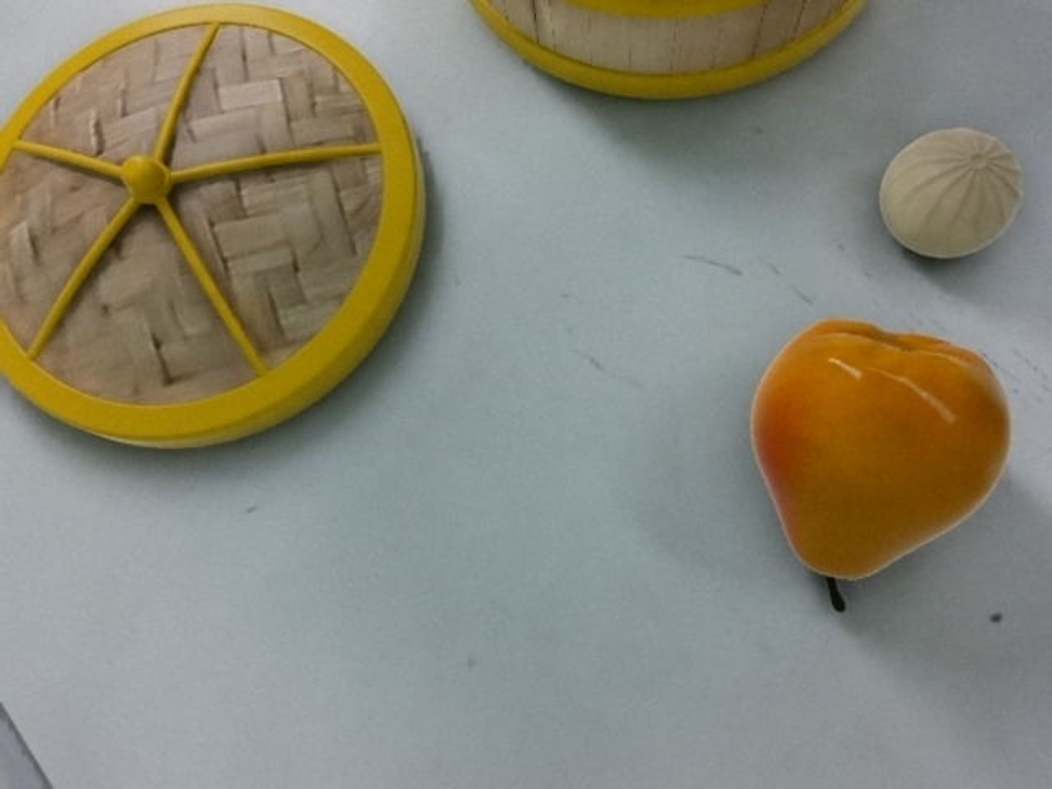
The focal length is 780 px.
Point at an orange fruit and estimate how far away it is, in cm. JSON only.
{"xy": [873, 413], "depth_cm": 24.0}
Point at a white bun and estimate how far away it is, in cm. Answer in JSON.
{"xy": [959, 204], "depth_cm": 29.5}
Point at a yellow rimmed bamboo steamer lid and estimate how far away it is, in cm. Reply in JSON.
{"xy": [201, 176], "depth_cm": 33.2}
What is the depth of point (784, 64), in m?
0.352
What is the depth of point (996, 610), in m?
0.289
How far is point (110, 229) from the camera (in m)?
0.330
